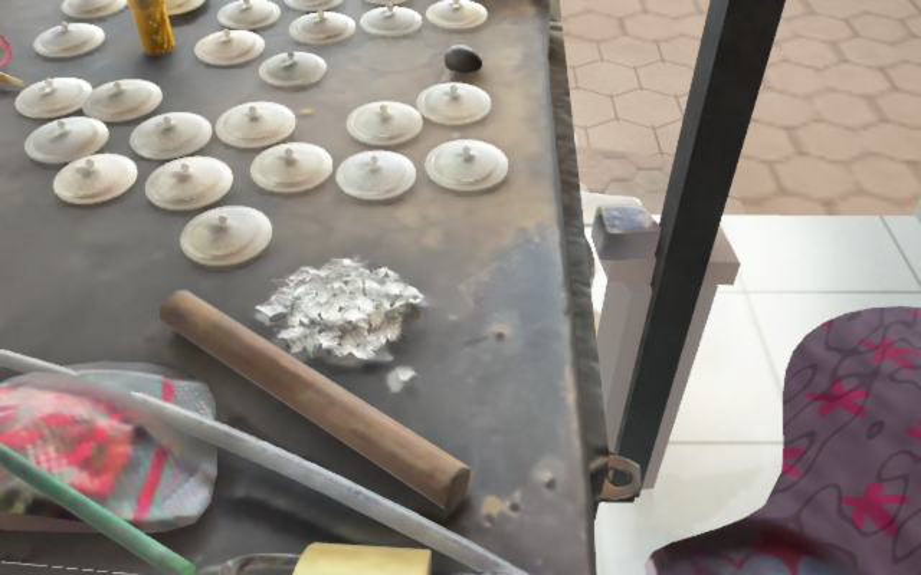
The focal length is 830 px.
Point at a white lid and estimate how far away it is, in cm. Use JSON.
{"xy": [114, 180], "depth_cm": 27.6}
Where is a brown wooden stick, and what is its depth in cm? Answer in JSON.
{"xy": [241, 351], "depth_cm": 21.4}
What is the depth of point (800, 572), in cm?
52.9
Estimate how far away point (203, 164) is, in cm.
28.1
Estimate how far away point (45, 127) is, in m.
0.297
